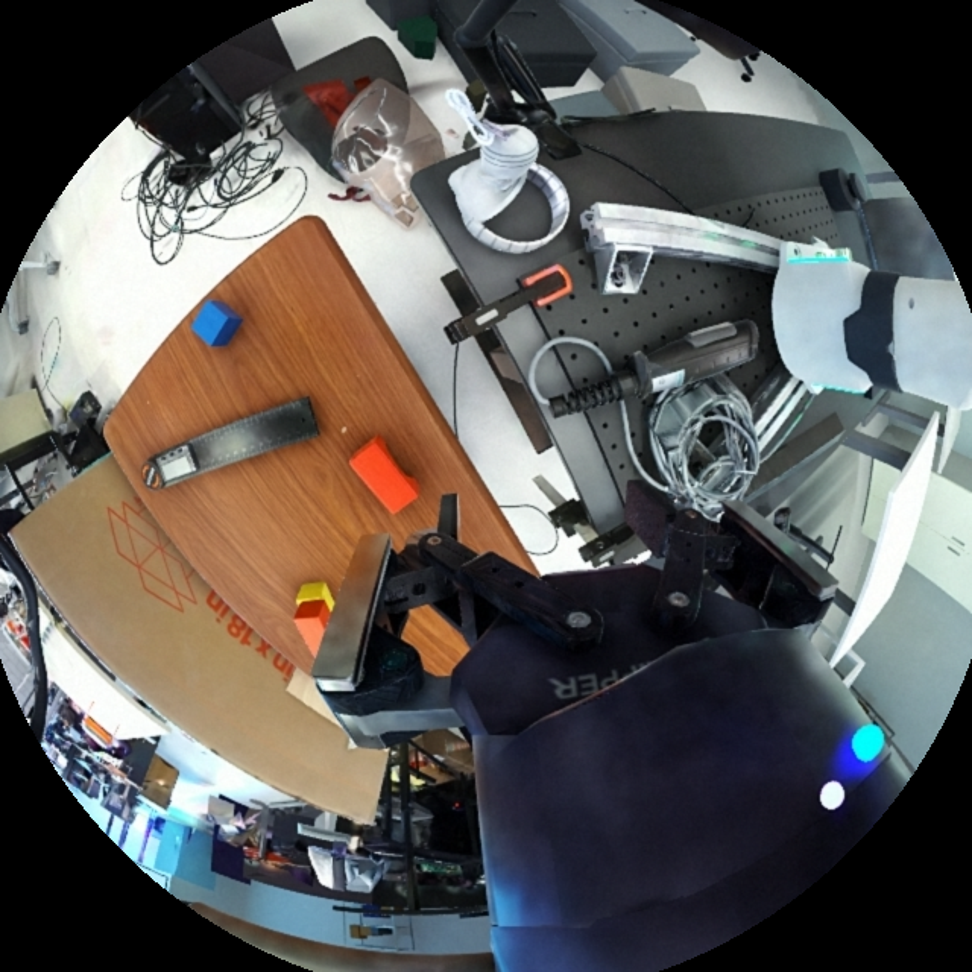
1. Move the jaws to point at the angle ruler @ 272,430: how far each way? Answer in a sentence.
I'd say 206 millimeters to the left and 10 millimeters up.
2. Along the tool's pointing axis, how far past the tip is the dark grey handheld controller @ 676,369? Tell me briefly.
140 millimeters more.
3. Say how far the tool tip is from the blue block @ 217,330. Tell me briefly.
About 281 millimeters.
